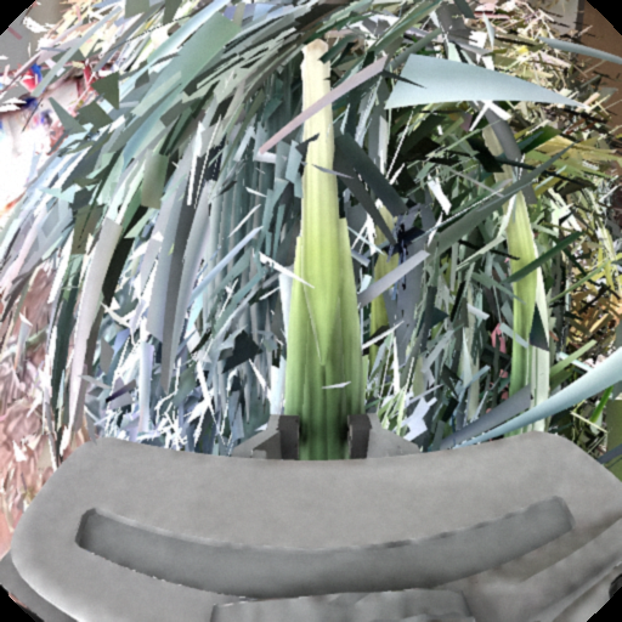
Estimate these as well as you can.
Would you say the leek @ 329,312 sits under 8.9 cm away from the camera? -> no
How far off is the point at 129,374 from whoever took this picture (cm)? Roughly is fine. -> The point at 129,374 sits about 25 cm away.
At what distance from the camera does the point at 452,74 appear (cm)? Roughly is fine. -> I'd say 10 cm.
